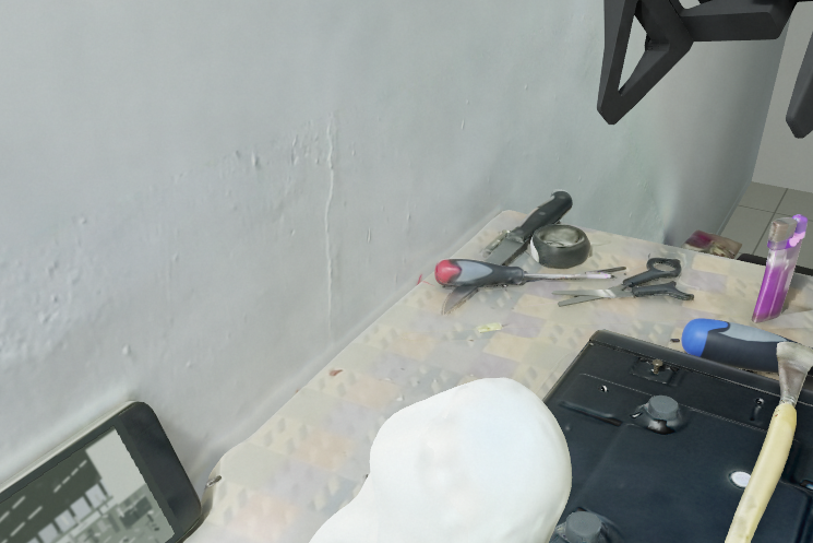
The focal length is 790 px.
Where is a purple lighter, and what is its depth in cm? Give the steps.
Pixel: (782, 242)
Edge pixels: (765, 321), (791, 217)
Size in pixels = sqrt((791 - 765)**2 + (321 - 217)**2) = 107 px
Real size ~ 7.4 cm
Depth = focal length * real size / size in pixels = 790 * 7.4 / 107 = 54.6 cm
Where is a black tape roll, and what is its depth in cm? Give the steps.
Pixel: (559, 251)
Edge pixels: (530, 246), (590, 246)
Size in pixels = 590 - 530 = 60 px
Real size ~ 4.6 cm
Depth = focal length * real size / size in pixels = 790 * 4.6 / 60 = 60.6 cm
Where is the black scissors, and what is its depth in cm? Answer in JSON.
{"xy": [617, 291], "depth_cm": 56.7}
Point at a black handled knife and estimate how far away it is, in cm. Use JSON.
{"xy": [560, 197], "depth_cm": 67.9}
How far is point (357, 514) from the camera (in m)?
0.097
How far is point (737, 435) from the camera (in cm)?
38.4
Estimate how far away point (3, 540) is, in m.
0.307
